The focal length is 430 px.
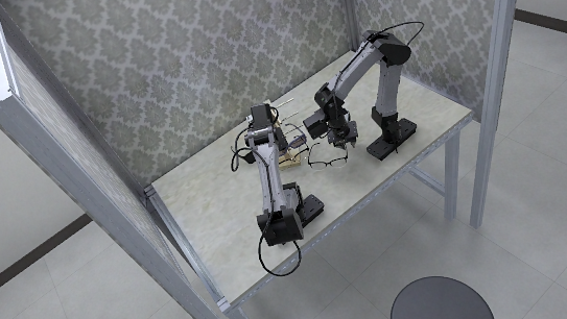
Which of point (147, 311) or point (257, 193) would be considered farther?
point (147, 311)

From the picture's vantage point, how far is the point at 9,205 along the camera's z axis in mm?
2400

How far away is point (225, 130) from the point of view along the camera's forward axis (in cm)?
186.7

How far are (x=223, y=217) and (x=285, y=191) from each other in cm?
33.8

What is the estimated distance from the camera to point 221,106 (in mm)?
1793

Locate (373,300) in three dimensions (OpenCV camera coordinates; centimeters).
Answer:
(40.5, 63.9, 196.4)

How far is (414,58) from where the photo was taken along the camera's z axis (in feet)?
5.834

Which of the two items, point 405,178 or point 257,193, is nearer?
point 257,193

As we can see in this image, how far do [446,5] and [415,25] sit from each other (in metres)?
0.189

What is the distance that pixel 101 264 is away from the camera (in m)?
2.508

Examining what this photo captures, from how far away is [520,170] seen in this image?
2.217 m

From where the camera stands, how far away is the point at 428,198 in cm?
224.4

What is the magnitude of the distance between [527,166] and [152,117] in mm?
1854

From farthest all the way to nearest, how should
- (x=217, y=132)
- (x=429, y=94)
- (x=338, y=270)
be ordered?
1. (x=338, y=270)
2. (x=217, y=132)
3. (x=429, y=94)

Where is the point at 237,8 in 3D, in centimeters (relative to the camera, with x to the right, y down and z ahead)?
(-17.3, -56.6, 160.5)

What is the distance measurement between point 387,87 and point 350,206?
407 mm

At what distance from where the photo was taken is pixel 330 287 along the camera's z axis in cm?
205.9
